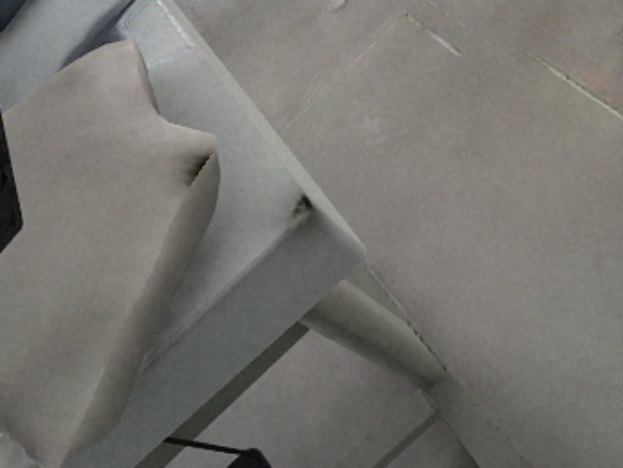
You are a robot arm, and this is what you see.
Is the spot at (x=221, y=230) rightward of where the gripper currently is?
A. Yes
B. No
B.
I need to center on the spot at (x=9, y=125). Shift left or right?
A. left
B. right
A.
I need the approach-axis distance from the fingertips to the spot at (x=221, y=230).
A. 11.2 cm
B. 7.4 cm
A.
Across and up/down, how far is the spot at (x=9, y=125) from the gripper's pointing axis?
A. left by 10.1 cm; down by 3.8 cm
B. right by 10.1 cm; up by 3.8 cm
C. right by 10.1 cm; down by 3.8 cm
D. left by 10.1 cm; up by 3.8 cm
A.
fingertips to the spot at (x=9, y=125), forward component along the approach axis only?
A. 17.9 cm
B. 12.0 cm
B.
